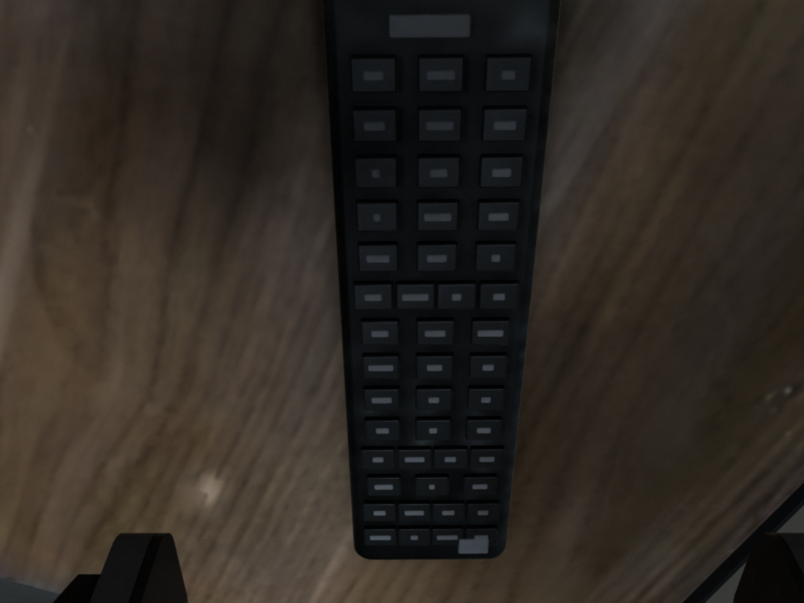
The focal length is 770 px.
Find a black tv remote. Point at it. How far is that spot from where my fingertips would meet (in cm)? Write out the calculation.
Where the fingertips would meet: pixel (460, 539), depth: about 12.1 cm
Black tv remote: pixel (418, 271), depth: about 15.7 cm
Ahead = object depth - fingertip depth = 15.7 - 12.1 = 3.6 cm
Right of the fingertips: about -0.6 cm
Down from the fingertips: about -4.4 cm
Straight-line distance = sqrt(ahead^2 + right^2 + down^2) = sqrt(3.6^2 + (-0.6)^2 + (-4.4)^2) = 5.7 cm
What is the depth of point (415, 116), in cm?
14.1
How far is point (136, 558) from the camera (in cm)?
10.4
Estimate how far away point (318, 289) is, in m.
0.18
